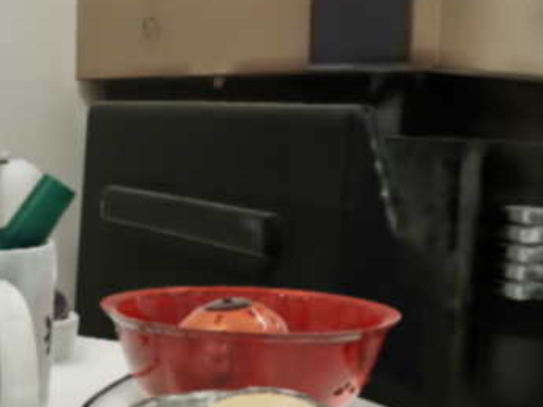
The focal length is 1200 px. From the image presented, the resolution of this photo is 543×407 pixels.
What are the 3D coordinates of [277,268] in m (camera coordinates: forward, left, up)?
(1.078, -0.006, -0.058)

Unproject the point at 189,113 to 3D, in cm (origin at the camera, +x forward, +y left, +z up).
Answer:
(124.2, 8.5, 9.3)

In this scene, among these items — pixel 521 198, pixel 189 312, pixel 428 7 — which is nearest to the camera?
pixel 189 312

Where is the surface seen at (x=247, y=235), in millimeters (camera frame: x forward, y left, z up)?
(1102, 22, -29)

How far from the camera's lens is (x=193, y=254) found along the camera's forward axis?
122.4 cm

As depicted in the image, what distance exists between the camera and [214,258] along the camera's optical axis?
118.5cm

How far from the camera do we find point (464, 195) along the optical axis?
1043 mm

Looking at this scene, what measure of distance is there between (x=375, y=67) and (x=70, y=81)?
68.9 centimetres

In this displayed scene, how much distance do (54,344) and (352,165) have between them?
33.4cm

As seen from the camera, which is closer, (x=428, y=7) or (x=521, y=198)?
(x=428, y=7)

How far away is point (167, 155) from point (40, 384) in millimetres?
768

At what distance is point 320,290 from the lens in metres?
1.017

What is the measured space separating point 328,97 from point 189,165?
23.7 cm

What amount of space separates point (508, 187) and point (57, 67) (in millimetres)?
721

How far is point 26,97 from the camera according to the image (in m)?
1.526

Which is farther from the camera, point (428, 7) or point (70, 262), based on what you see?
point (70, 262)

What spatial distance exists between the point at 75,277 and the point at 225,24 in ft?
1.719

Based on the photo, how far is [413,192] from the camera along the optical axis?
1.013 metres

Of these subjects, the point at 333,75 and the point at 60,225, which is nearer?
the point at 333,75

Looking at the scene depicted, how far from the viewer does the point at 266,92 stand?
114.3 cm

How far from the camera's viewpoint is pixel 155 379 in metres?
0.609

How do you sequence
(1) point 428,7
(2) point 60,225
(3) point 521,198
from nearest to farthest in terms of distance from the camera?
(1) point 428,7
(3) point 521,198
(2) point 60,225

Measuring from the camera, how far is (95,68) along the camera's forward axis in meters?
1.484
